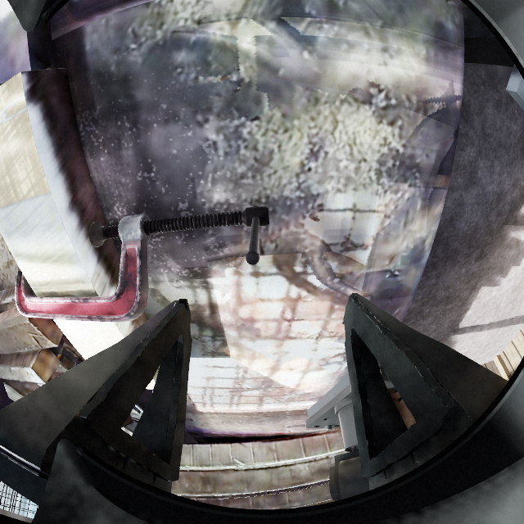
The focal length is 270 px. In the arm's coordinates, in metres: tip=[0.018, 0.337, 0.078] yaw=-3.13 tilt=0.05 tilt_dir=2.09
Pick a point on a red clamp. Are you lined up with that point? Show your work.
Red clamp: at (137, 290)
Spot straight below the gripper: (261, 225)
Error right in the image ≈ -0.075 m
Error up in the image ≈ -0.022 m
Image right, in the arm's axes = (cos(yaw), sin(yaw)) = (cos(-3.13), sin(-3.13)) = (-1.000, -0.012)
Image up, in the arm's axes = (-sin(yaw), cos(yaw)) = (0.012, -1.000)
Move = error right × image right + error up × image up = -0.075 × (-1.000, -0.012) + (-0.022) × (0.012, -1.000) = (0.075, 0.023) m
Goal = tip + move = (0.018, 0.337) + (0.075, 0.023) = (0.093, 0.360) m
Distance to move = √(0.075² + 0.023²) = 0.078 m
Lined up (within 0.02 m)? 0.078 ≥ 0.02, so no
